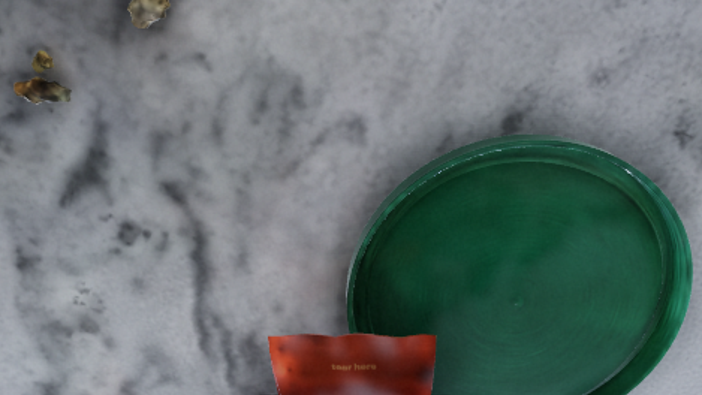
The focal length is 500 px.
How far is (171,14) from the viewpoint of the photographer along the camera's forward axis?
0.108m

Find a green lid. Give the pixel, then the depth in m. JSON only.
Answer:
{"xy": [548, 344], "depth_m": 0.134}

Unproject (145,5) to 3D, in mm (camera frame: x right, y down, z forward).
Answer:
(-42, -39, 102)

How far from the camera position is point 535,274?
0.126m

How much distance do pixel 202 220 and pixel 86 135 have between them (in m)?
0.033

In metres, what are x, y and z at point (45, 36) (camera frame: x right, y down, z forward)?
(-0.067, -0.035, 0.109)

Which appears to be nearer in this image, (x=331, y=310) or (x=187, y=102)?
(x=187, y=102)

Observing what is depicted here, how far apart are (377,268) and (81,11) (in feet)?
0.294

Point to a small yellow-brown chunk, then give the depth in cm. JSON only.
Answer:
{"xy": [141, 11], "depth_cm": 10.2}

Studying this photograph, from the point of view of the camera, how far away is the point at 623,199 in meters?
0.119

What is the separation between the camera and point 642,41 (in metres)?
0.112

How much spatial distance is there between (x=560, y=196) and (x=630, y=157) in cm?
2.1

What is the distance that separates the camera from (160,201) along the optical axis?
0.405ft

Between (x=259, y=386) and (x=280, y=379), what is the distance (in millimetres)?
40

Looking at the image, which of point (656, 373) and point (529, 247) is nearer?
point (529, 247)

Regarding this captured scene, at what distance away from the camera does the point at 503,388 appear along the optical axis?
13.9 centimetres

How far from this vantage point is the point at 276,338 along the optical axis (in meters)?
0.105

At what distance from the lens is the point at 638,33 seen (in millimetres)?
111
